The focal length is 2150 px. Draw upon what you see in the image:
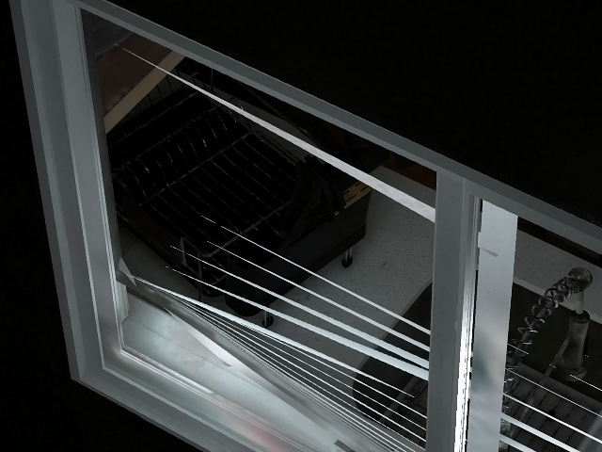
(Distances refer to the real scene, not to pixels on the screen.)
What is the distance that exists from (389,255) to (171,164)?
17.03 inches

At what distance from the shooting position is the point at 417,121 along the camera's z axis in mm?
2480

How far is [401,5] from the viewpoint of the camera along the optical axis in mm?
2362

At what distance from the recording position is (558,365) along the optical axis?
3.388 metres

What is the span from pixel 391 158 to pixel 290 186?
1.383 metres

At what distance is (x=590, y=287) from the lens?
3.731 metres

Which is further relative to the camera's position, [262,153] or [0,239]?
[262,153]

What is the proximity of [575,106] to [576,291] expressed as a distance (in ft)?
3.067

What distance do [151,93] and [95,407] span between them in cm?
83.7

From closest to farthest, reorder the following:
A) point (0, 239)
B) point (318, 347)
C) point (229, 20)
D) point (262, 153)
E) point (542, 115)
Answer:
1. point (542, 115)
2. point (229, 20)
3. point (0, 239)
4. point (318, 347)
5. point (262, 153)

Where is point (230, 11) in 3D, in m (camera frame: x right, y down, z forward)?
(-0.083, -0.253, 2.547)

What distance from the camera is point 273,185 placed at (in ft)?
12.578

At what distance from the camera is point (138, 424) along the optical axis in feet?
11.089

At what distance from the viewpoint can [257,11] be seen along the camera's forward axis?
8.261 ft

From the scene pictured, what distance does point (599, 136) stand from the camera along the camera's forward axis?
2314mm

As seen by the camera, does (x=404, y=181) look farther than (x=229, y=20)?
Yes

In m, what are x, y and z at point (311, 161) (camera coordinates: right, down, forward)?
(0.018, -0.105, 3.509)

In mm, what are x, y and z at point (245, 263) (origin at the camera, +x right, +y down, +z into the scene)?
(-94, 62, 3615)

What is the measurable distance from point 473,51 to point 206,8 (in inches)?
15.10

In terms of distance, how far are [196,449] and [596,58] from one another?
50.85 inches

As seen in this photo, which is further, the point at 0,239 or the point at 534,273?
the point at 534,273

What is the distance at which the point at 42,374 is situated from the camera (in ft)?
11.352

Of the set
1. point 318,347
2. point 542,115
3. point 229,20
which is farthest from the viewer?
point 318,347
